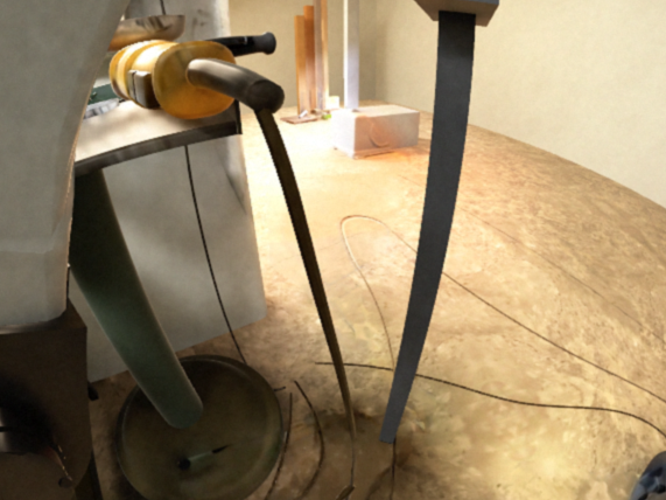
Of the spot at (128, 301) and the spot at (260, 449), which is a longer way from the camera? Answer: The spot at (260, 449).
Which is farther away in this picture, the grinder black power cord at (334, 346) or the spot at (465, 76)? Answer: The spot at (465, 76).
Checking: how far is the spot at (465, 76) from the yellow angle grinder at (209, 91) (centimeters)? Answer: 29.2 cm.
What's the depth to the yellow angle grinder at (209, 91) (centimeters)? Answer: 16.0 cm.
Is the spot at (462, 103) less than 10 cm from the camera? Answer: No.
